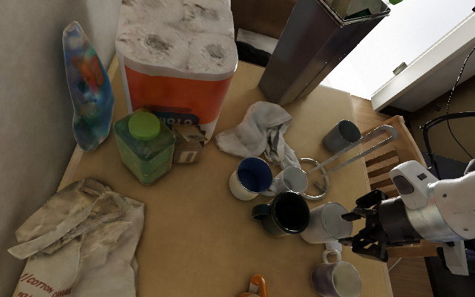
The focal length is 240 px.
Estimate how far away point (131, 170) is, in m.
0.586
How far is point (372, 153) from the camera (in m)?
2.000
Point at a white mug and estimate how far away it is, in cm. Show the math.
Position in the image: (248, 181)
Edge pixels: (229, 181), (272, 174)
Apparent span = sqrt((272 - 229)^2 + (181 - 174)^2) = 44 px
Physical span ≈ 11.5 cm
Distance = focal length * physical span / apparent span = 240 * 11.5 / 44 = 62.7 cm
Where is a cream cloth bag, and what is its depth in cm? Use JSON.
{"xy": [73, 249], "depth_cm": 41.8}
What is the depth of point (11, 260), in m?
0.449
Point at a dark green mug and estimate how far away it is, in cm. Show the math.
Position in the image: (289, 203)
Edge pixels: (262, 227), (307, 204)
Apparent span = sqrt((307 - 262)^2 + (227 - 204)^2) = 51 px
Physical span ≈ 12.9 cm
Distance = focal length * physical span / apparent span = 240 * 12.9 / 51 = 60.7 cm
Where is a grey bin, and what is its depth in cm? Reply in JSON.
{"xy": [314, 57], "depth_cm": 61.8}
